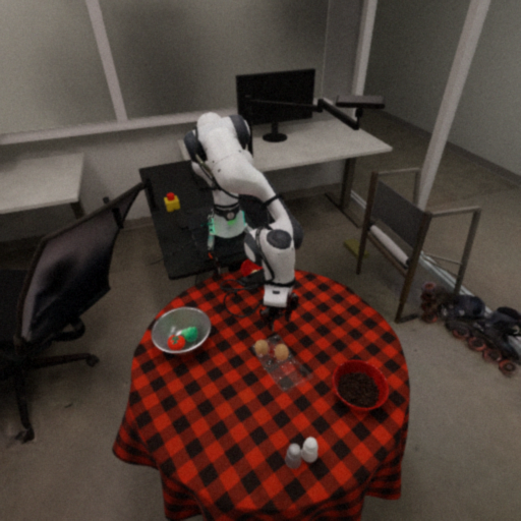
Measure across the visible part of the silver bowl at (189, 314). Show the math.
Real size ≈ 19.9 cm
Edge pixels: (151, 331), (210, 331)
Apparent size = 210 - 151 = 59 px
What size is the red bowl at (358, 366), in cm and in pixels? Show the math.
Real size ≈ 16.0 cm
Edge pixels: (333, 385), (388, 385)
Apparent size = 388 - 333 = 55 px
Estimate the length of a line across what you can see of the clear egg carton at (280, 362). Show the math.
Real size ≈ 10.4 cm
Edge pixels: (267, 373), (291, 354)
Apparent size = √((291 - 267)² + (373 - 354)²) = 31 px
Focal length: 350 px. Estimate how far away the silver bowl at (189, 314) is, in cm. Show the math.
Depth = focal length × real size / apparent size = 350 × 19.9 / 59 = 118.1 cm
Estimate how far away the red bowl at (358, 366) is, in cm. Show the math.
Depth = focal length × real size / apparent size = 350 × 16.0 / 55 = 101.8 cm
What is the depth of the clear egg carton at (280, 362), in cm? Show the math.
Depth = focal length × real size / apparent size = 350 × 10.4 / 31 = 117.4 cm
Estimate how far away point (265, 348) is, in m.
1.145
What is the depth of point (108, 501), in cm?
150.1
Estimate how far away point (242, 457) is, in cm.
93.4
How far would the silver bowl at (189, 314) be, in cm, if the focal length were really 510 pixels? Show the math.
Depth = focal length × real size / apparent size = 510 × 19.9 / 59 = 172.0 cm
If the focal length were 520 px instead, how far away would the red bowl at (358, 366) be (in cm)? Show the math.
Depth = focal length × real size / apparent size = 520 × 16.0 / 55 = 151.3 cm
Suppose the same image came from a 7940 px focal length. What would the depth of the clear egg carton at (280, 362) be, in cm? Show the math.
Depth = focal length × real size / apparent size = 7940 × 10.4 / 31 = 2663.7 cm
